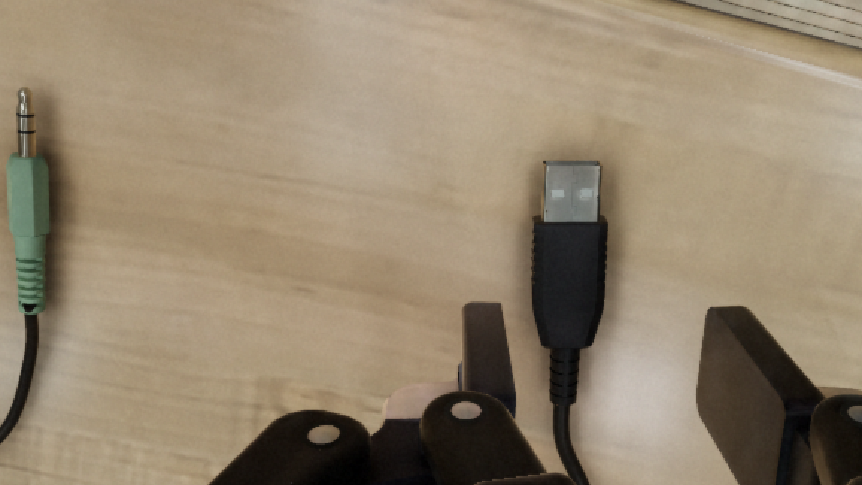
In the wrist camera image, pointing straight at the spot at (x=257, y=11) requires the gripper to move up.
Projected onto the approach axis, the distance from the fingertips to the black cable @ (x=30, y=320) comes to four centimetres.
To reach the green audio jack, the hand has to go left.
